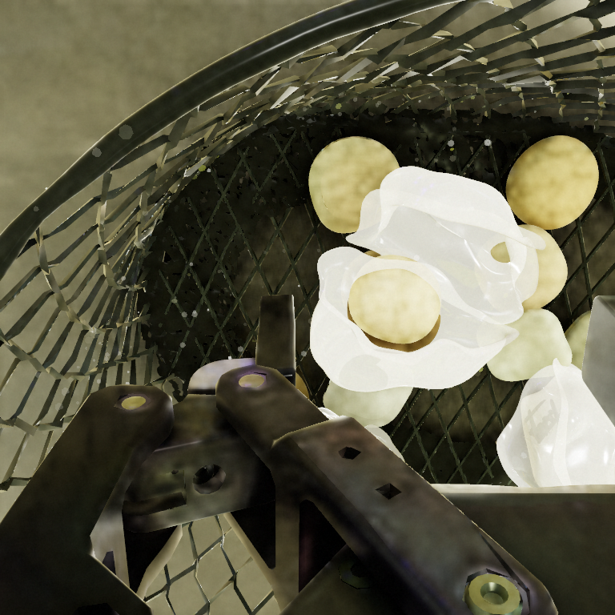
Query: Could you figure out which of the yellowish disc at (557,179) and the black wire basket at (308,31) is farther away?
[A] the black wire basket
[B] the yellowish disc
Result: B
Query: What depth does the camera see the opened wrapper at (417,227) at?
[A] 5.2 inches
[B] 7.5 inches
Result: B
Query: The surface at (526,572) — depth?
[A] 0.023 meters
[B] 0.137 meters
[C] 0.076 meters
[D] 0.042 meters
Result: C
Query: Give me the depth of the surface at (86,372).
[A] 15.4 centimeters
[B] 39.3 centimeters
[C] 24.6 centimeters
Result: A
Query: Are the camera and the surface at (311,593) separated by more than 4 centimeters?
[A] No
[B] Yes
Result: B
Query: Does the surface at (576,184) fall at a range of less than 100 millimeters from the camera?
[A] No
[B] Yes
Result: A
